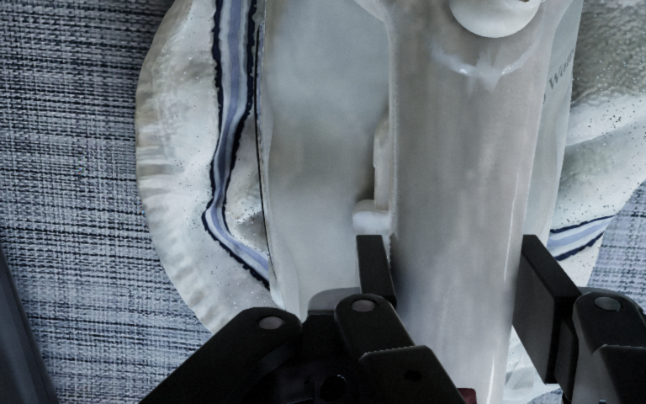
Tell me by how much the dark gray remote control at [47, 383] is farther from the camera than the spot at pixel [537, 29]. Give it in metres.

0.183 m

How far away does the spot at pixel [599, 316] sit from the point where this was shot (metres)?

0.120 m

the spot at pixel [373, 121] further than 0.085 m from cam
Yes or no?

Yes

For the log: distance between the spot at pixel [599, 316] and the dark gray remote control at [47, 383] (metres)?

0.273 m

Estimate the distance from the camera to the spot at pixel [407, 101]. Give it in metres.

0.136 m

Out of the spot at pixel [302, 185] and the spot at pixel [253, 267], which is closer in?

The spot at pixel [302, 185]

Find the distance between the spot at pixel [611, 200] and the camera. Give it in metres.

0.261 m

How long would a straight line from the spot at pixel [373, 121] to the spot at pixel [302, 185] be (metres)?

0.036 m

